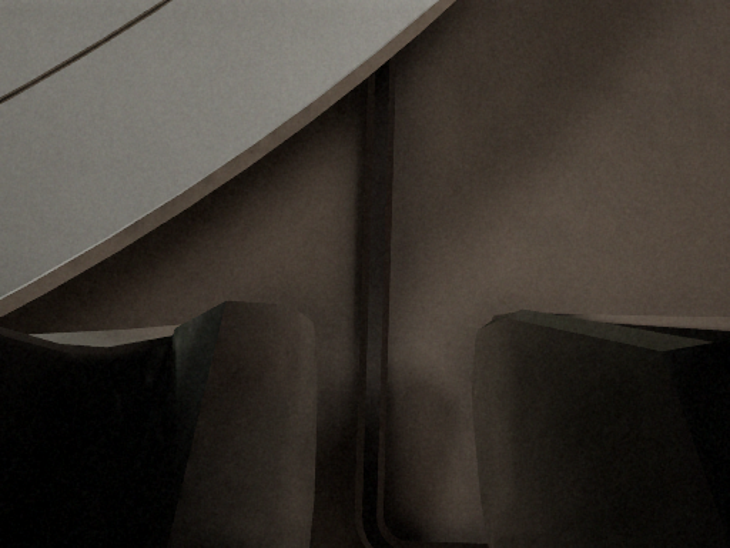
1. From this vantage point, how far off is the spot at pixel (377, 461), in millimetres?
The spot at pixel (377, 461) sits about 102 mm away.
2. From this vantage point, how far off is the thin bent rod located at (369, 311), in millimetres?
The thin bent rod located at (369, 311) sits about 103 mm away.
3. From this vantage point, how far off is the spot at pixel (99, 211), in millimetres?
The spot at pixel (99, 211) sits about 69 mm away.
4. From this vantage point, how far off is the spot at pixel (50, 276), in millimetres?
The spot at pixel (50, 276) sits about 69 mm away.
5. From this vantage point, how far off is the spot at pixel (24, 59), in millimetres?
The spot at pixel (24, 59) sits about 69 mm away.
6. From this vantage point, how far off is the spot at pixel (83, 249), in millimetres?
The spot at pixel (83, 249) sits about 68 mm away.
